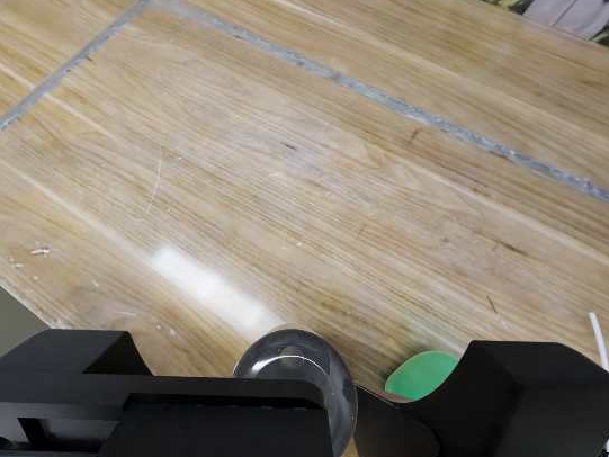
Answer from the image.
How far off is the point at (575,340) from whoever took this picture in cm? A rough figure will do. Tell me briefly.
Maybe 27 cm.

i need the depth for the point at (104,220)
[cm] A rough figure will do. Tell me briefly.
Maybe 27 cm.

From the camera's point of view, is the point at (396,437) or the point at (581,77) farther away? Tell me briefly.
the point at (581,77)

Estimate the true distance between the point at (104,220) and the point at (581,77). [cm] A rough figure will do. Tell me briefly.
roughly 69 cm

